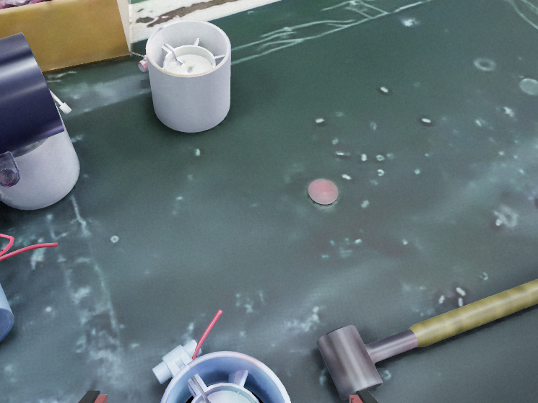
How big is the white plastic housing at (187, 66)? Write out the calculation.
Physical span ≈ 7.7 cm
Endpoints: (169, 23), (214, 126)
Apparent span = √((214 - 169)² + (126 - 23)²) = 112 px
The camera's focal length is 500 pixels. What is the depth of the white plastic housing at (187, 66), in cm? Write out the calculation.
Distance = focal length · physical span / apparent span = 500 · 7.7 / 112 = 34.4 cm
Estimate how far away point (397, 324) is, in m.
0.281
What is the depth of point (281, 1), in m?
0.444
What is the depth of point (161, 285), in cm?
29.2
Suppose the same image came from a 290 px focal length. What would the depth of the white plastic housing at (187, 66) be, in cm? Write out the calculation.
Distance = focal length · physical span / apparent span = 290 · 7.7 / 112 = 19.9 cm
